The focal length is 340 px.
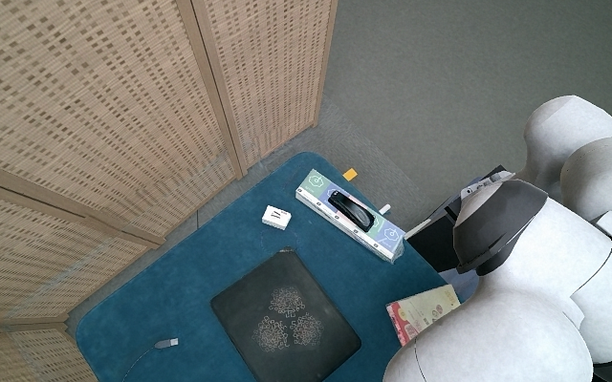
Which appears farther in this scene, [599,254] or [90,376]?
[90,376]

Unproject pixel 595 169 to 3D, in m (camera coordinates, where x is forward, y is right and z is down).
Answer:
(0.347, 0.296, -0.022)

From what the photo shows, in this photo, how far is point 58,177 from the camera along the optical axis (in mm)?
805

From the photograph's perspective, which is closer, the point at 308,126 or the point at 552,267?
the point at 552,267

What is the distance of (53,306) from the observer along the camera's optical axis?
4.110 ft

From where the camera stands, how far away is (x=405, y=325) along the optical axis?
727 millimetres

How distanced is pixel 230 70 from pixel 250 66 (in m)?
0.074

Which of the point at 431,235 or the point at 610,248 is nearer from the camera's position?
the point at 610,248

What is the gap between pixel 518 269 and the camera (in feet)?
0.997

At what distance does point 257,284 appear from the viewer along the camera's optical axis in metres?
0.780

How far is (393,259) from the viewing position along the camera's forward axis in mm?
784

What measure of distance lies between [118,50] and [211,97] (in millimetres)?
359

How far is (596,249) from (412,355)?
18.7 centimetres

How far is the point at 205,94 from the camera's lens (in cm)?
101.7

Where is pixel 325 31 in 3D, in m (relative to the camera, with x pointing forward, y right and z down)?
(1.197, 0.069, -0.562)

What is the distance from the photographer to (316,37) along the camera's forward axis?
118.5cm

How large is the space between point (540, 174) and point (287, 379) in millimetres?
630

